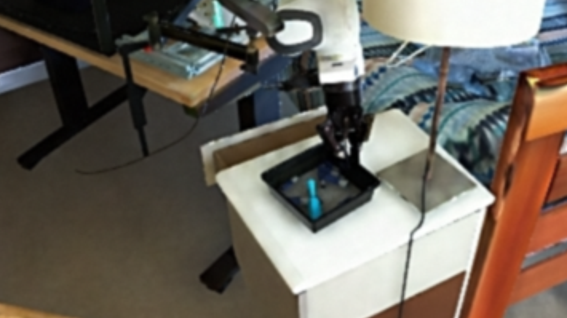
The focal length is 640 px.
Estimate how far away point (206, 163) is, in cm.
150.8
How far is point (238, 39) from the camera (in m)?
1.558
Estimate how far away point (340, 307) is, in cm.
125.4
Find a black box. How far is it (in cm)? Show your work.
Pixel: (280, 173)
Endpoints: (283, 206), (357, 162)
Apparent size = sqrt((357 - 283)^2 + (206 - 162)^2) = 86 px
True size ≈ 17.1 cm
Depth = focal length * true size / apparent size = 640 * 17.1 / 86 = 127.3 cm
